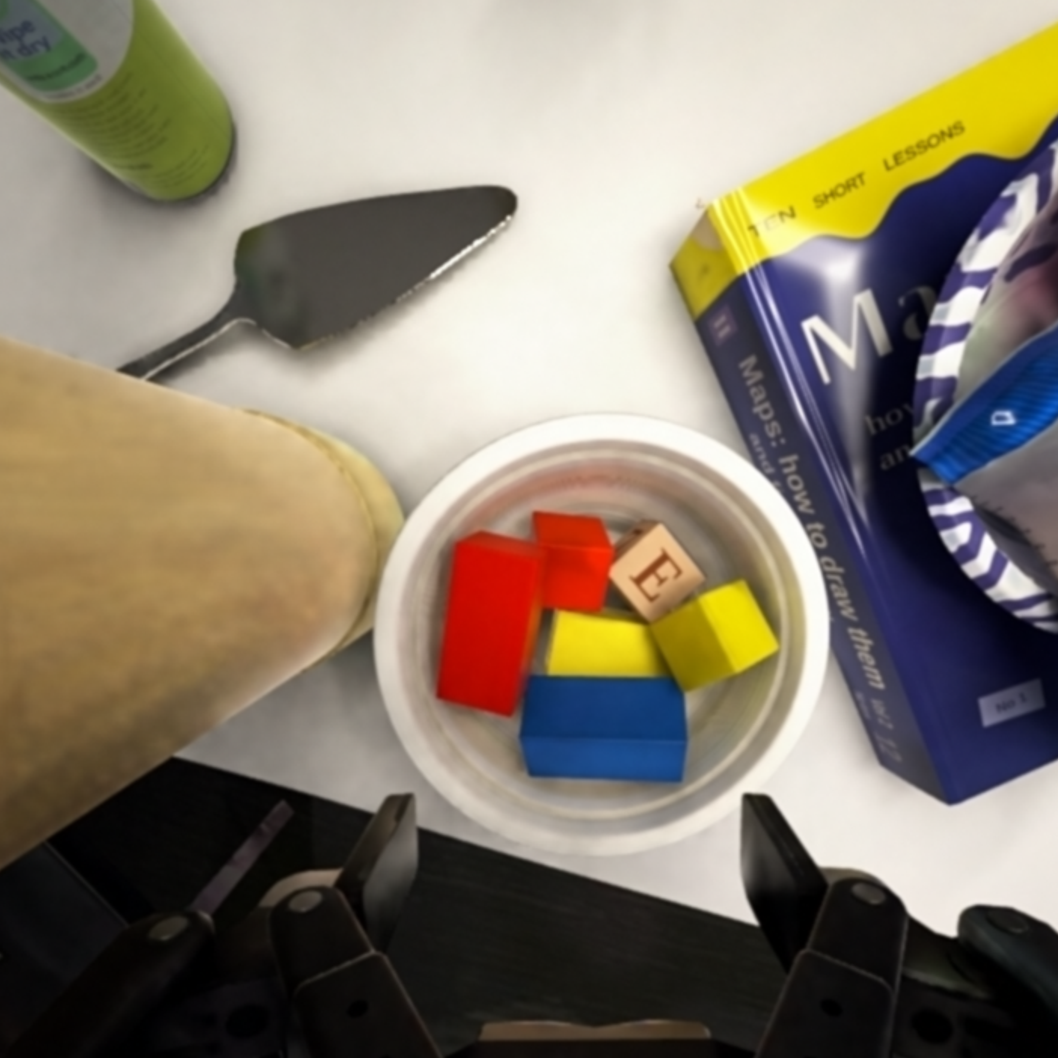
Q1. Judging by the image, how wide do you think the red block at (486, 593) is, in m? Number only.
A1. 0.034

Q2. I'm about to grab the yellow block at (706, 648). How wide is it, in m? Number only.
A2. 0.038

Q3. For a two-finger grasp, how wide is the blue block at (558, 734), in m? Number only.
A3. 0.039

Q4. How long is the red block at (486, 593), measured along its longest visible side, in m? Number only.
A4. 0.063

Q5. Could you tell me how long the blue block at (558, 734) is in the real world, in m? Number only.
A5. 0.059

